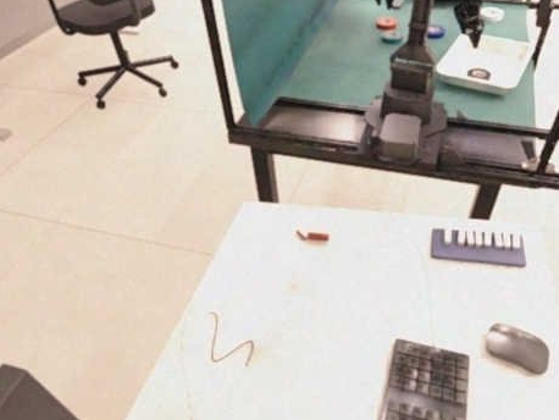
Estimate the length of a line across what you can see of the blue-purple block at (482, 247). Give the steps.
Physical span: about 17.9 cm
Opposite edges: (430, 243), (524, 251)
Span in pixels = sqrt((524 - 430)^2 + (251 - 243)^2) = 94 px
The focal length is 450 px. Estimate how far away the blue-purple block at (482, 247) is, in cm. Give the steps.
Distance = focal length * physical span / span in pixels = 450 * 17.9 / 94 = 85.7 cm
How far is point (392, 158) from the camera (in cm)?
102.0
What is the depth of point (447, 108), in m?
1.23
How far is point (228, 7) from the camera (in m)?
0.98
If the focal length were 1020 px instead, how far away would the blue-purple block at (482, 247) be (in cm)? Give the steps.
Distance = focal length * physical span / span in pixels = 1020 * 17.9 / 94 = 194.2 cm
